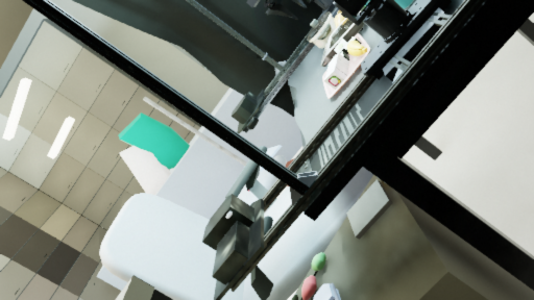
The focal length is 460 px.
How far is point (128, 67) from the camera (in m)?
0.743
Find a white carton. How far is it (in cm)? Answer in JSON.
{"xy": [380, 201], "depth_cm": 99.5}
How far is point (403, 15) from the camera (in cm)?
82.0
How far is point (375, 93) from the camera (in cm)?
87.1
